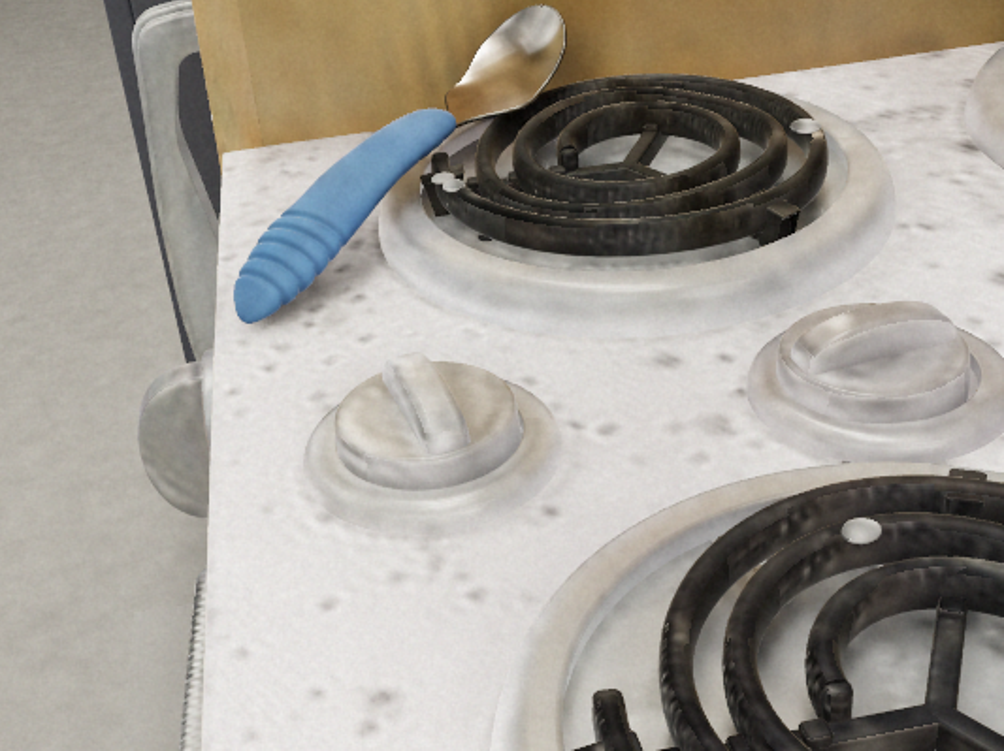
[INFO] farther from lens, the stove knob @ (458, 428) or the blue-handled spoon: the blue-handled spoon
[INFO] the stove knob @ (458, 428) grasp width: 0.037 metres
